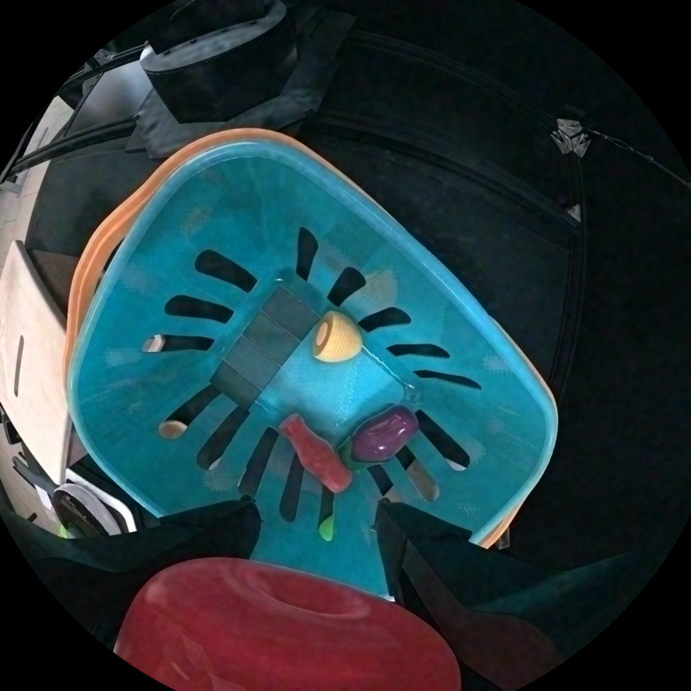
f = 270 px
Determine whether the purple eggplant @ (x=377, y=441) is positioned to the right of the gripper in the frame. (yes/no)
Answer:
yes
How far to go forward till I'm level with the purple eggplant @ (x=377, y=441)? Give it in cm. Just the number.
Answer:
12.5
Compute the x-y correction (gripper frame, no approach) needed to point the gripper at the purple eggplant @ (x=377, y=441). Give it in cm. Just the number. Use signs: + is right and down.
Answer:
3.4, 1.1
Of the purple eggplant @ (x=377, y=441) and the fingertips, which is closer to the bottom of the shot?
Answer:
the fingertips
